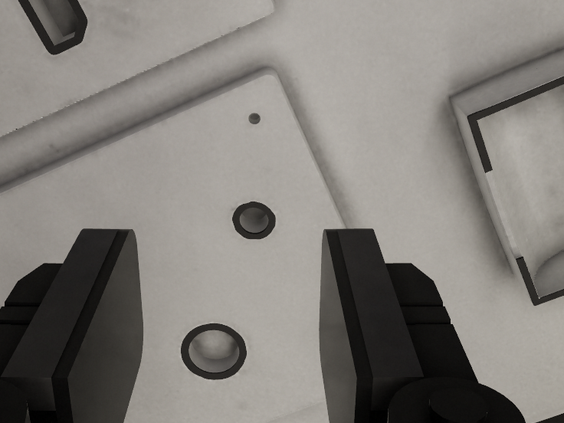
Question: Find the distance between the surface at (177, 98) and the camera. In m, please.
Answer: 0.228 m

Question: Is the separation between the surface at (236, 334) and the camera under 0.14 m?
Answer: No

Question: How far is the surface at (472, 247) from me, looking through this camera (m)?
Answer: 0.252 m

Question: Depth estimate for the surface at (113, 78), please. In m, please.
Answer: 0.217 m

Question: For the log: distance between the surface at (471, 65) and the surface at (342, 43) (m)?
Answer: 0.038 m

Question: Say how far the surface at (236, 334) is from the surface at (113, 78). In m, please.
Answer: 0.091 m

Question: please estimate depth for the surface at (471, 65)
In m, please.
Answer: 0.227 m

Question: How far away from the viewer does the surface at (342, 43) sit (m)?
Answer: 0.223 m

